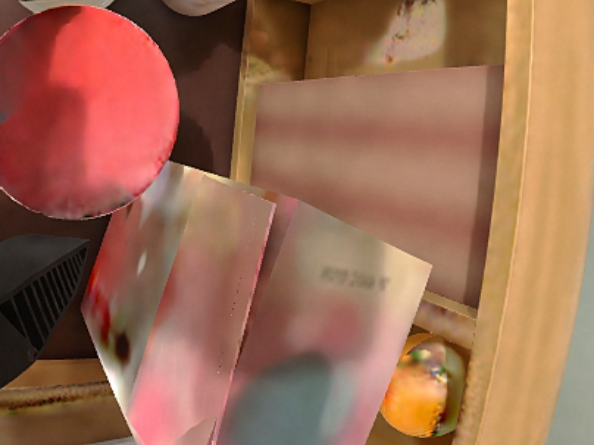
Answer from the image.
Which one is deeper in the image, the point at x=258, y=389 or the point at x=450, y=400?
The point at x=450, y=400

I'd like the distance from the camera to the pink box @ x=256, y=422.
13.4 centimeters

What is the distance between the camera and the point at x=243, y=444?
13.4 centimeters

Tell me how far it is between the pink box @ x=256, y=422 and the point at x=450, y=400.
7.2 centimeters

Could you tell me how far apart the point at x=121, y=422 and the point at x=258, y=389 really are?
17.6 centimeters

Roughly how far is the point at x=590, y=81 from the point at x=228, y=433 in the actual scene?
14.5 centimeters

